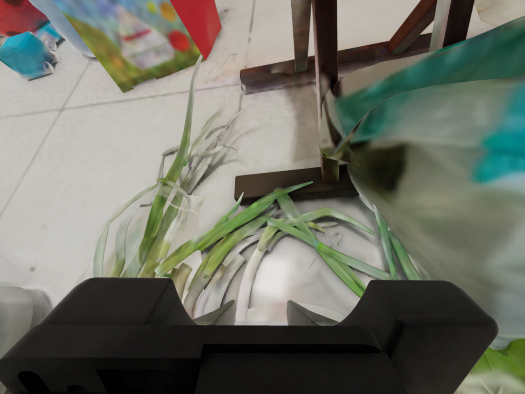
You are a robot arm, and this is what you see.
Straight-line distance, gripper fingertips to the long green onion @ (252, 266)? (in centimetres)
9.3
How much do the fingers need to go left or right to get in line with pixel (370, 166)? (in centimetres) Count right as positive.
8.7
Please say distance from gripper finger tip until the green onion @ (368, 270). (in centimetres)
12.4
How far is pixel (370, 166) in front of your fingers, counting only the gripper's forward direction? (in centimetres)
6.1
What is the separation between the fingertips and pixel (233, 281)? (in centimetres)
10.7
Do we move right or left to line up with pixel (199, 277)?
left
Do the fingers need to come up or go down in the wrist cam's view to aim at pixel (370, 166)?
up
If the gripper moves 10 cm in the direction it points, is it still short of pixel (199, 277), or not? Answer yes or no.
No.
